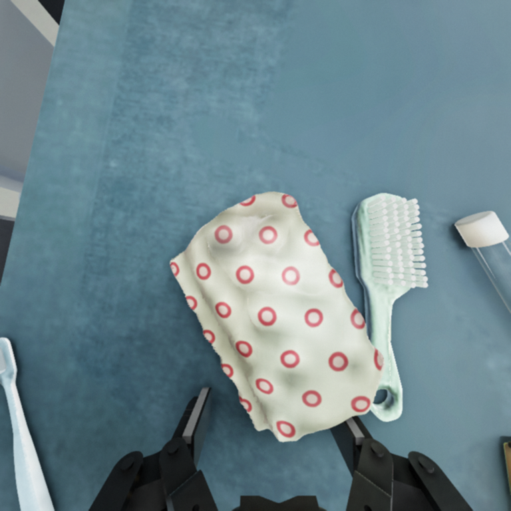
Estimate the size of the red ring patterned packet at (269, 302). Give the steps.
Real size: about 14.1 cm
Edges: (220, 212), (337, 425)
Size in pixels = sqrt((337 - 220)^2 + (425 - 212)^2) = 243 px
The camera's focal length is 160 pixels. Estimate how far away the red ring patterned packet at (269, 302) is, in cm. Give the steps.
Depth = focal length * real size / size in pixels = 160 * 14.1 / 243 = 9.3 cm
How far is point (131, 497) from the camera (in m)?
0.07
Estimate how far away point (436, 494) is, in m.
0.07
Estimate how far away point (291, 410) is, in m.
0.10
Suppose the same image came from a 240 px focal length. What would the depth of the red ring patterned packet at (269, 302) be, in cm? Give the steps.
Depth = focal length * real size / size in pixels = 240 * 14.1 / 243 = 13.9 cm
